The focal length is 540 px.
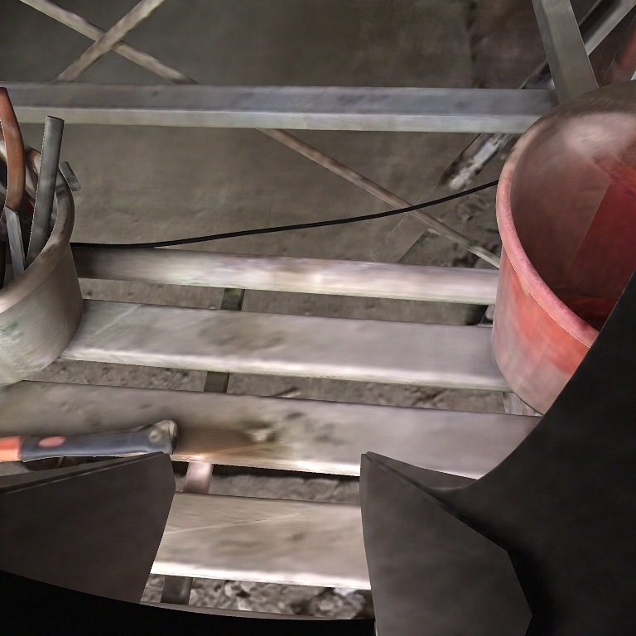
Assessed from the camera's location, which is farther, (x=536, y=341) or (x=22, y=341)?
(x=22, y=341)

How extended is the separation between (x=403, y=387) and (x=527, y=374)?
108.2cm

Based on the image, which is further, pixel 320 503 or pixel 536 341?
pixel 320 503

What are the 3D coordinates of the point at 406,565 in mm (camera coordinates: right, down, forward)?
(12, 33, 72)

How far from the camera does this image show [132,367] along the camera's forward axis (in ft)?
5.334

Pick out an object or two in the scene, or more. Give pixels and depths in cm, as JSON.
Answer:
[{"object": "dark grey rod", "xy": [55, 128], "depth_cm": 47.0}, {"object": "black power cord", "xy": [489, 185], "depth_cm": 76.8}, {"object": "orange handled pliers", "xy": [15, 151], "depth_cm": 52.9}]

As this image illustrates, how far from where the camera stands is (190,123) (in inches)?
37.30

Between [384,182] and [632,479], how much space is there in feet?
6.779

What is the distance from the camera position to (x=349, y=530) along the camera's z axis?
19.41 inches

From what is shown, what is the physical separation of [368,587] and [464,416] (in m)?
0.188

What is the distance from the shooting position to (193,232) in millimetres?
1881

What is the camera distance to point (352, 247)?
1.847 meters

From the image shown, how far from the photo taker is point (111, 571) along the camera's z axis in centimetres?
9.2

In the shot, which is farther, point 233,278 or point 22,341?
point 233,278

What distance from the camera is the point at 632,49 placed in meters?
0.903

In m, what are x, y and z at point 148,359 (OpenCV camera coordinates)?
(-0.184, 0.046, 0.590)

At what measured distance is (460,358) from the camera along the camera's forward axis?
583 mm

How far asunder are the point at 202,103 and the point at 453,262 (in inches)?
43.67
